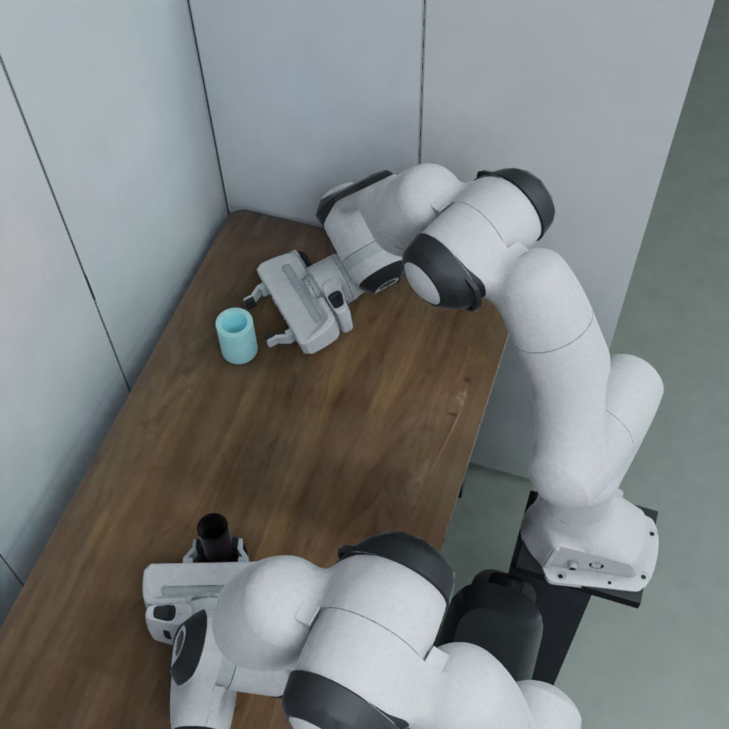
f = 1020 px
How far is the light blue hollow cylinder at column 236, row 333 from the spot at pixel column 661, row 638 (cm)? 122cm
How far off is the light blue hollow cylinder at column 236, row 333 from whoever took this picture (cm)? 173cm
180cm — is the spot at pixel column 411, row 554 closer than that to the camera? Return a boolean. true
Report the depth value at the spot at pixel column 467, row 515. Give it in cm. 244cm
what's the real distance the spot at pixel column 411, row 554 to the spot at pixel column 467, row 515
Give it in cm. 149cm
Checking: how far is the spot at pixel column 198, row 509 from the spot at pixel column 297, row 481 (cm)? 16cm
Report the depth value at the spot at pixel column 661, row 638. Give it in cm. 226cm
